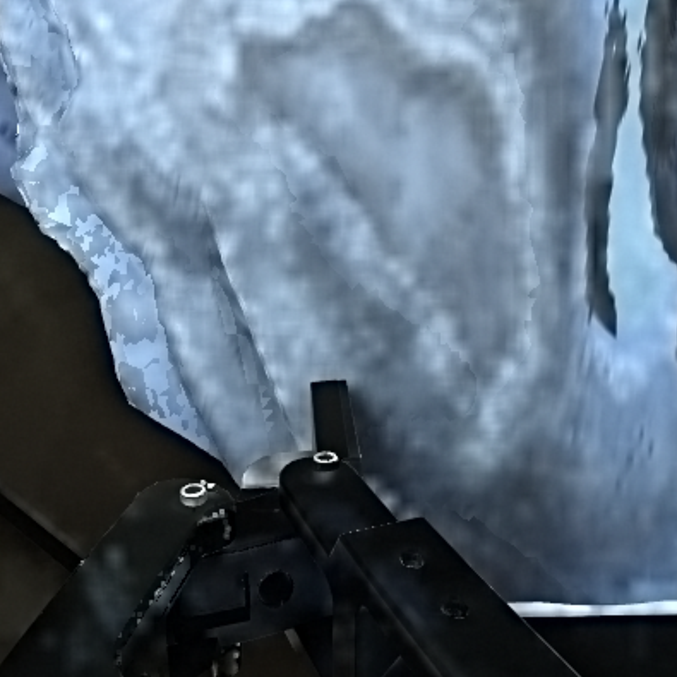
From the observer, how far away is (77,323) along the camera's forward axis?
221 mm

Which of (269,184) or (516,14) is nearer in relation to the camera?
(516,14)

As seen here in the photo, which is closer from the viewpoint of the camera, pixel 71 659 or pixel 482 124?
pixel 71 659

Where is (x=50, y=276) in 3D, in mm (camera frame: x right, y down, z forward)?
(-83, -18, 231)

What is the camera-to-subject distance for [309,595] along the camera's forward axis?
0.121 metres

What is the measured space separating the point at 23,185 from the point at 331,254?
90 millimetres

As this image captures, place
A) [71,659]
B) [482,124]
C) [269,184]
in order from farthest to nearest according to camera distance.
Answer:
[269,184] > [482,124] > [71,659]

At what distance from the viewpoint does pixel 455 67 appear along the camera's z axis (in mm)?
111

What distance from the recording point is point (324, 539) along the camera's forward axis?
0.106 meters

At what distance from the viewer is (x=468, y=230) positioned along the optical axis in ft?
0.432

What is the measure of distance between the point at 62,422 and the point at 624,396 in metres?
0.125

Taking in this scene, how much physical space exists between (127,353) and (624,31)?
13.8 cm

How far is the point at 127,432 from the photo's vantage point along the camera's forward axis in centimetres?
19.8

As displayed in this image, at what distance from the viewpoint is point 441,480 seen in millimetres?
145

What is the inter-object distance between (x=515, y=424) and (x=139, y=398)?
0.107 meters

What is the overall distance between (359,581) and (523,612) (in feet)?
0.065

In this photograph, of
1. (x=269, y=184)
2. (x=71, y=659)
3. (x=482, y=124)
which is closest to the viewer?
(x=71, y=659)

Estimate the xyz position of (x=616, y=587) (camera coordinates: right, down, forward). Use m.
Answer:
(0.040, 0.036, 0.126)

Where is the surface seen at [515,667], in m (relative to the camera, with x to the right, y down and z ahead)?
(0.016, 0.030, 0.079)

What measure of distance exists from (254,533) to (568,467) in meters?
0.049

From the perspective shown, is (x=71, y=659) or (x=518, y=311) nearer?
(x=71, y=659)

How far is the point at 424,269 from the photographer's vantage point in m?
0.153

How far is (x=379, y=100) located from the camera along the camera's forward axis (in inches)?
5.11
